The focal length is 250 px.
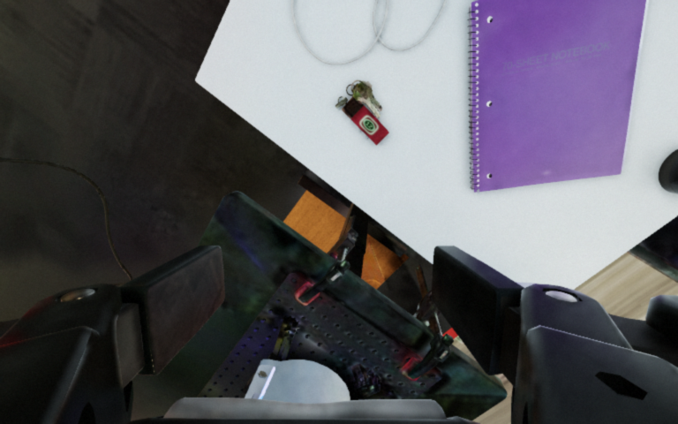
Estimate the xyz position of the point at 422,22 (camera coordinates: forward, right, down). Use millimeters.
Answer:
(362, 121, -275)

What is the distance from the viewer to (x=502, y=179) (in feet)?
1.304

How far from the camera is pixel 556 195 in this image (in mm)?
404

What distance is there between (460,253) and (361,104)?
1.213ft

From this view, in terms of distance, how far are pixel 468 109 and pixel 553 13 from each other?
144mm

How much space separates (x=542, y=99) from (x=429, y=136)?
0.517ft

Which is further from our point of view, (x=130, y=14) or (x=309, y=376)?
(x=130, y=14)

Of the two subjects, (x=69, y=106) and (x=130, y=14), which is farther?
(x=69, y=106)

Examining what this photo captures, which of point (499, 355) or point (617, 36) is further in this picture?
point (617, 36)

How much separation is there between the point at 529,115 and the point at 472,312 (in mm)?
423

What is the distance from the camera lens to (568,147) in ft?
1.216

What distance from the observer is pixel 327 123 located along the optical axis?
423 mm

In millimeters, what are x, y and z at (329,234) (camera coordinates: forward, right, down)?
(1279, -48, 116)

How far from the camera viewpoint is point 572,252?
0.426 metres

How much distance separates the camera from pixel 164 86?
1177mm

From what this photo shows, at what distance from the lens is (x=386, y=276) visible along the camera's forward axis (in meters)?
1.303

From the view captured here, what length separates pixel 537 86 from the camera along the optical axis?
354mm
